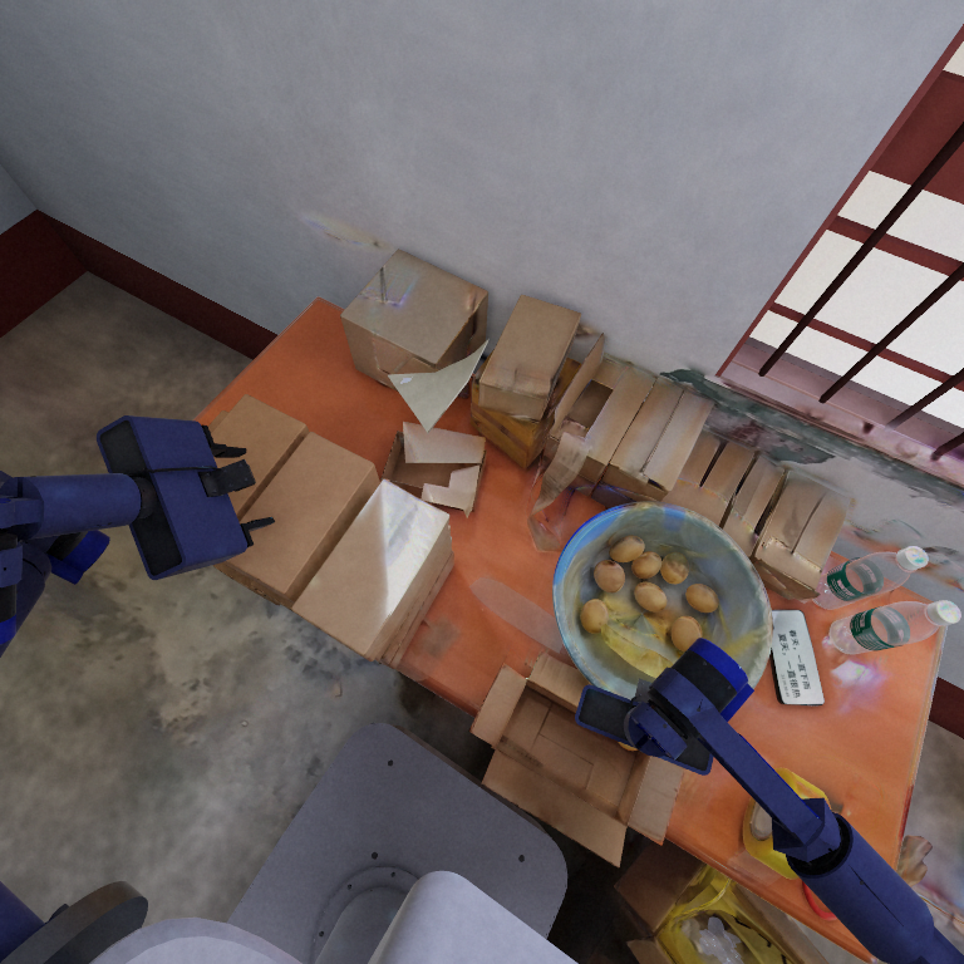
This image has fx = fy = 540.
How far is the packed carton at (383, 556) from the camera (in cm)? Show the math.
Real span ≈ 20.4 cm
Edges: (331, 636), (422, 499)
Span in the image = sqrt((422 - 331)^2 + (636 - 499)^2) = 164 px
Distance = focal length * real span / span in the image = 540 * 20.4 / 164 = 67.2 cm
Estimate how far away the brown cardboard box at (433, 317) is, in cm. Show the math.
Real span ≈ 26.7 cm
Edges: (377, 381), (465, 281)
Span in the image = sqrt((465 - 377)^2 + (381 - 281)^2) = 133 px
Distance = focal length * real span / span in the image = 540 * 26.7 / 133 = 108.4 cm
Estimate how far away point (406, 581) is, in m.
0.673
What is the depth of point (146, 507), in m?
0.480
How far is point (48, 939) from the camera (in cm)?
27.4
